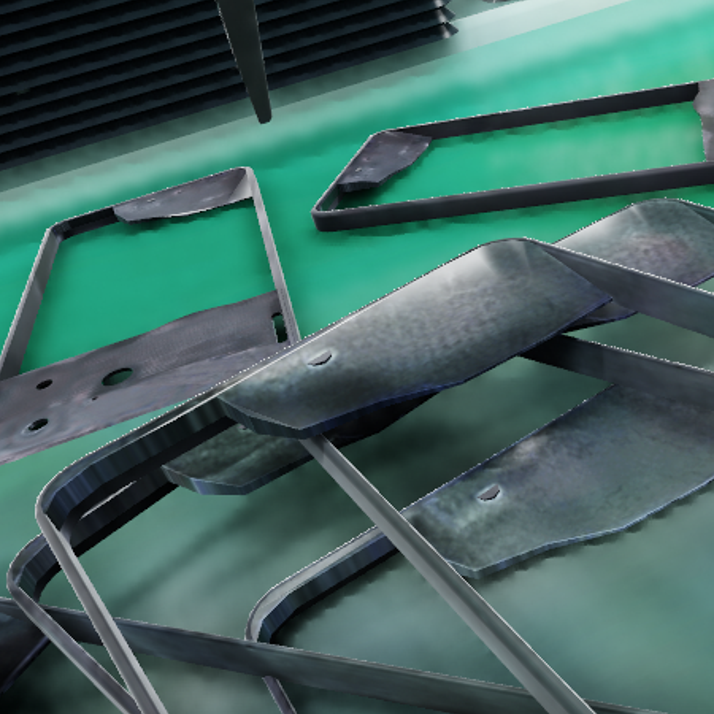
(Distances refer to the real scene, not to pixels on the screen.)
Compute the norm of the vector from pixel (700,654) to pixel (259,427).
=> 2.4 inches
Give me the depth of pixel (89,567).
=> 5.6 inches
is pixel (414,99) further away than 20 inches from cam
(Y/N)
=> N
does pixel (675,689) sit closer to the lens than pixel (405,457) does
(Y/N)
=> Y
what is distance between pixel (675,689) and pixel (405,457)
=> 2.5 inches
